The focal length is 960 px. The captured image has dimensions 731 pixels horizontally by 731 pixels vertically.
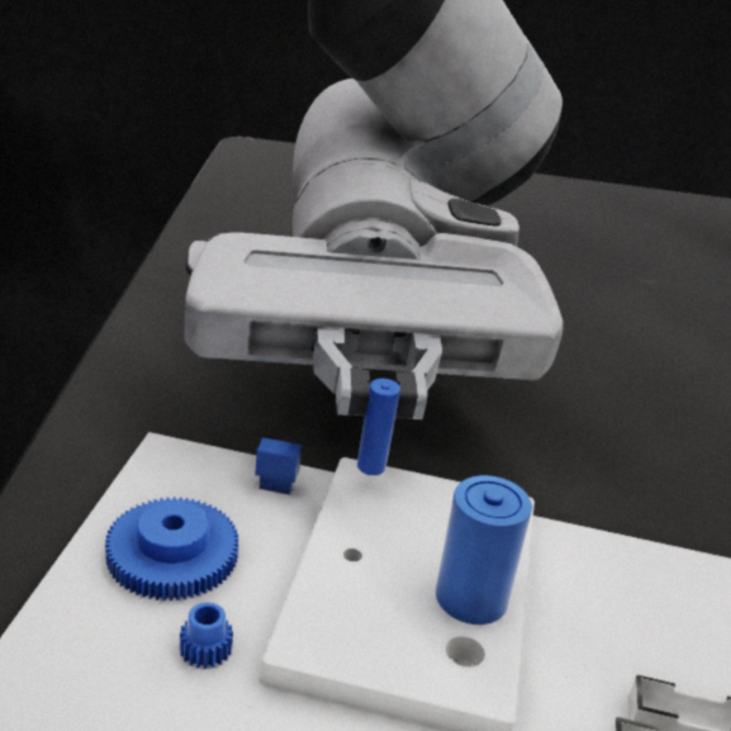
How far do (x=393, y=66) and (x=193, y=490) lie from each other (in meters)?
0.26

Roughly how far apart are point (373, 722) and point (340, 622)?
0.04 metres

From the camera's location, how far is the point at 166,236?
0.79m

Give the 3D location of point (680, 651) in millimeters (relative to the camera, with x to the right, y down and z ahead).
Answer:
(146, 132, 441)

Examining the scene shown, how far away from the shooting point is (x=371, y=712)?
1.283 feet

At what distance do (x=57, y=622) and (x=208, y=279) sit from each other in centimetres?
18.6

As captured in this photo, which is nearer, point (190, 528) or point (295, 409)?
point (190, 528)

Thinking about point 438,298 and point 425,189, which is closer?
point 438,298

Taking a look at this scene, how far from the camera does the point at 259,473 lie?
1.643 feet

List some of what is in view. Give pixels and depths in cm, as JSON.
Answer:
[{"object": "thin blue cylinder", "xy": [381, 402], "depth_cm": 46.0}, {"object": "big blue gear", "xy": [158, 565], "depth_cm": 43.7}, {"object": "small blue gear", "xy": [209, 641], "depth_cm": 39.8}, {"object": "thick blue cylinder", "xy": [493, 546], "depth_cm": 39.8}]

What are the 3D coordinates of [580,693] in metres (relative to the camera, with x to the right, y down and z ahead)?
(0.093, 0.142, 0.413)

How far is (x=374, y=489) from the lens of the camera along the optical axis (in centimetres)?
49.7

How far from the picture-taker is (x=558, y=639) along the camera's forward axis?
17.29 inches

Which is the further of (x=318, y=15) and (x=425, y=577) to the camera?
(x=318, y=15)

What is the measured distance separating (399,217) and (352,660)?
0.828 feet

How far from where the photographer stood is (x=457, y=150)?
57.3 centimetres

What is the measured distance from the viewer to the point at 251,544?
0.47 metres

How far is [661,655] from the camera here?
1.436 ft
